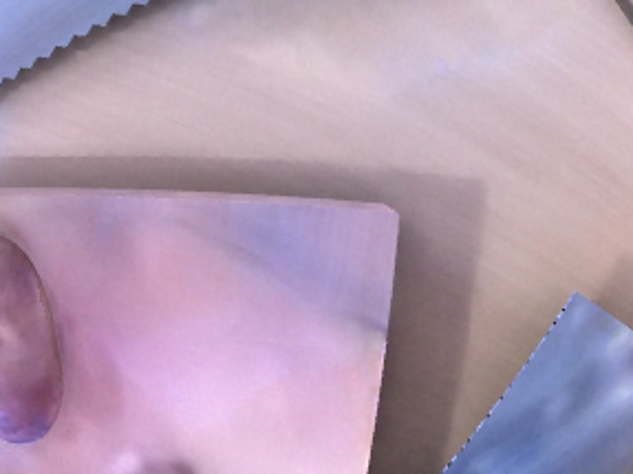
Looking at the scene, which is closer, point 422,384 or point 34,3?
point 34,3

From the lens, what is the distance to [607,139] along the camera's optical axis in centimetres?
14.7

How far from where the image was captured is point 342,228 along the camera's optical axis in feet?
0.413

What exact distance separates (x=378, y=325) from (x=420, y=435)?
54 millimetres

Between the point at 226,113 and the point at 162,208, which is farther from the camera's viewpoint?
the point at 226,113

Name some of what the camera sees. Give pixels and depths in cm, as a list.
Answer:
- pinkish wooden board (69,415): 13.2 cm

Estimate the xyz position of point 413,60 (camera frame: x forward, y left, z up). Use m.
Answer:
(0.143, -0.027, 0.048)

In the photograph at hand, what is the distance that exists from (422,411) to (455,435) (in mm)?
15

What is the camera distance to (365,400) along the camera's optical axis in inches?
5.22

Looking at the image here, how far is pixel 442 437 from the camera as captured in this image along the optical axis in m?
0.161

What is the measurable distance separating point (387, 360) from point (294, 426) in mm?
37

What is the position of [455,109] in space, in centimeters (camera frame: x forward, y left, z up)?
(14.5, -3.9, 3.6)

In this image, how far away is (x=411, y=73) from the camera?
5.66 inches

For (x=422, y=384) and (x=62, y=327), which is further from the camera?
(x=422, y=384)

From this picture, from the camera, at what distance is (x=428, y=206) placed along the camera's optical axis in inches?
5.88

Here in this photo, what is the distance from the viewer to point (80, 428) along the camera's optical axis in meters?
0.133

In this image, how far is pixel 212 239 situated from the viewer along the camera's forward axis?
12.5cm

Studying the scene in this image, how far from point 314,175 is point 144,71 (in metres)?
0.055
